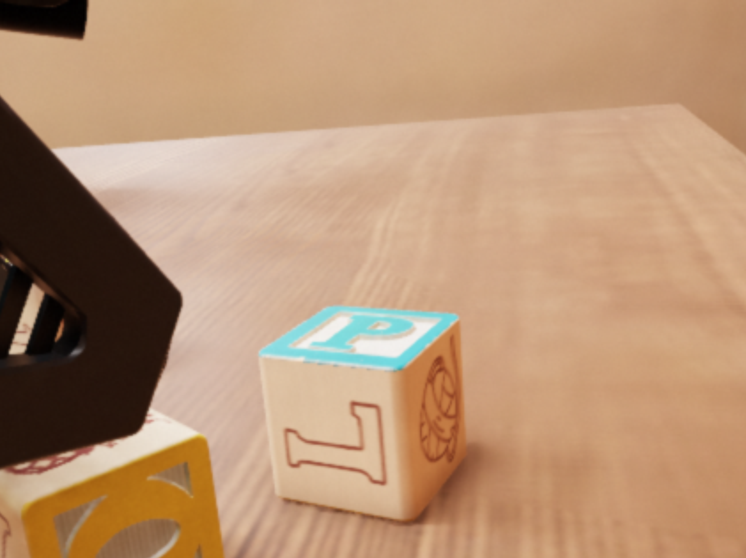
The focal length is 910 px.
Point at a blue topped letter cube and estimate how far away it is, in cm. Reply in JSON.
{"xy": [351, 422], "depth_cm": 16.2}
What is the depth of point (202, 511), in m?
0.140
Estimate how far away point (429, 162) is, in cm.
55.4
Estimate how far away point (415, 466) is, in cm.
16.2
